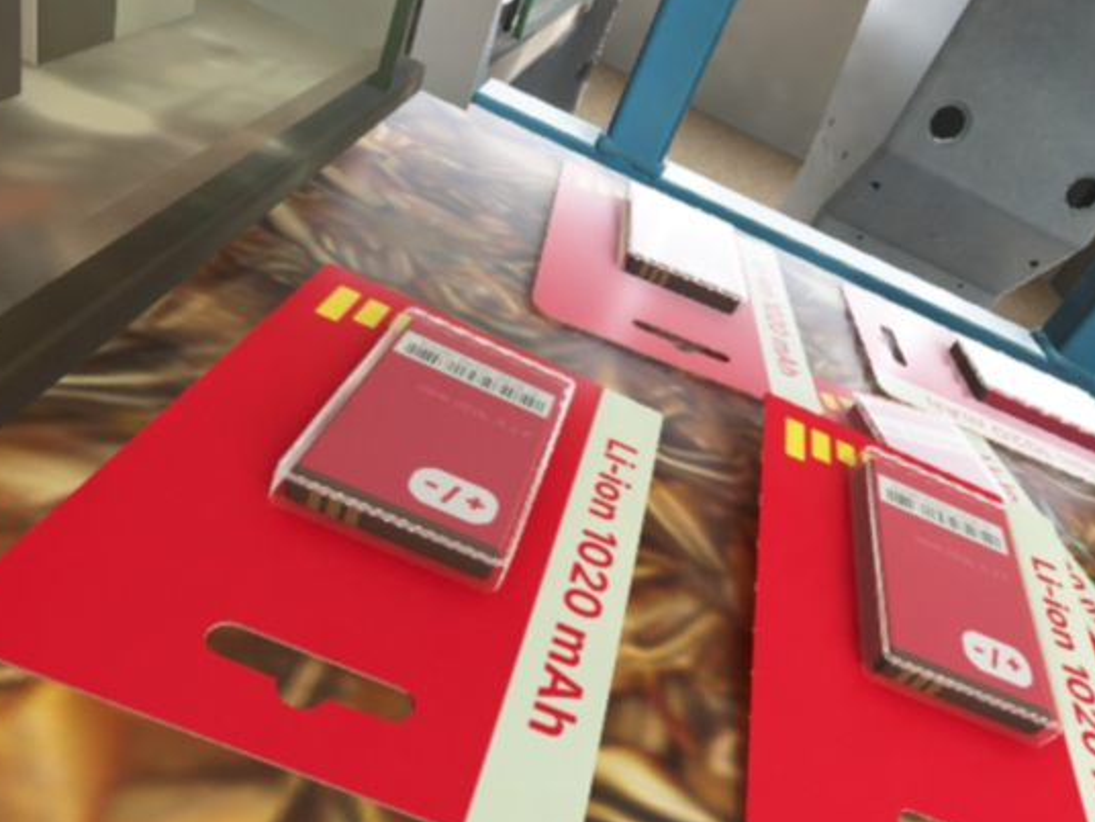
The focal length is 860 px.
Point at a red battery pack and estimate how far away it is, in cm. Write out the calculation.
Pixel: (446, 522)
Endpoints: (122, 447), (621, 634)
Size in pixels = √((621 − 122)² + (634 − 447)²) = 533 px
Physical size ≈ 8.0 cm
Distance from the camera = focal length × physical size ÷ size in pixels = 860 × 8.0 ÷ 533 = 12.9 cm
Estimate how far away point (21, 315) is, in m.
0.126
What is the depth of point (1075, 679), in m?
0.173
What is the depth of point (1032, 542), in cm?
20.2
